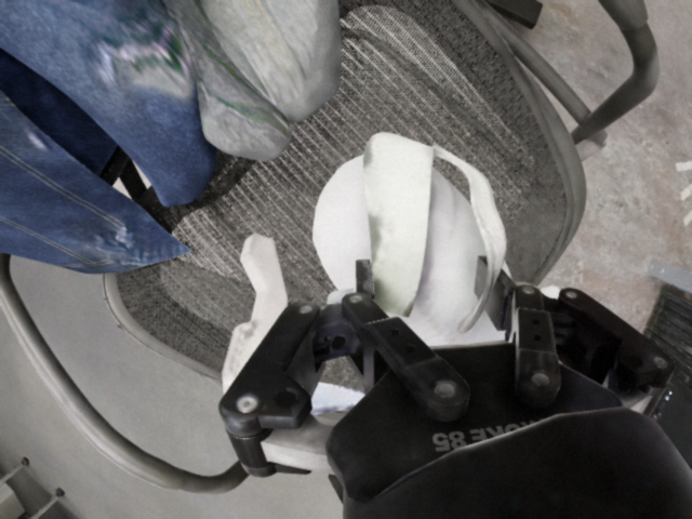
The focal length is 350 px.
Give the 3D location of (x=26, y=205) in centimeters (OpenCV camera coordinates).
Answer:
(-26.7, -4.5, 20.2)

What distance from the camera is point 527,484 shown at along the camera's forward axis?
34mm

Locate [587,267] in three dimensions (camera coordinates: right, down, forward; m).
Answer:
(0.631, 0.021, 0.759)

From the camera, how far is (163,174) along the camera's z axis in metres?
0.254

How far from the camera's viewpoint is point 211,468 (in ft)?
3.723

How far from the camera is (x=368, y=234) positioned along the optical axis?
17.2 centimetres

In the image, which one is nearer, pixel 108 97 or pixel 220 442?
pixel 108 97

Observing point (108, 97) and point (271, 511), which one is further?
point (271, 511)

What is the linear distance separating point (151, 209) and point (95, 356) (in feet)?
3.878

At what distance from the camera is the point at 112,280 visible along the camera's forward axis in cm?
32.9

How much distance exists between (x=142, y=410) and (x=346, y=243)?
1395mm

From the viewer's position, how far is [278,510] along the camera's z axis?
113.0cm

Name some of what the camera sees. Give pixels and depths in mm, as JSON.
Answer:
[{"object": "dark grey office chair", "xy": [150, 305], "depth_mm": 349}]

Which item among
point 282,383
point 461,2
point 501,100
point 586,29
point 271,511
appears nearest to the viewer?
point 282,383

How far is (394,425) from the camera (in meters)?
0.075

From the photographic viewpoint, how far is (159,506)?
1.311 m

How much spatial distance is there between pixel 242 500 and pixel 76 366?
0.932 metres

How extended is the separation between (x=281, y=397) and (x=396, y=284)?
3.46 inches
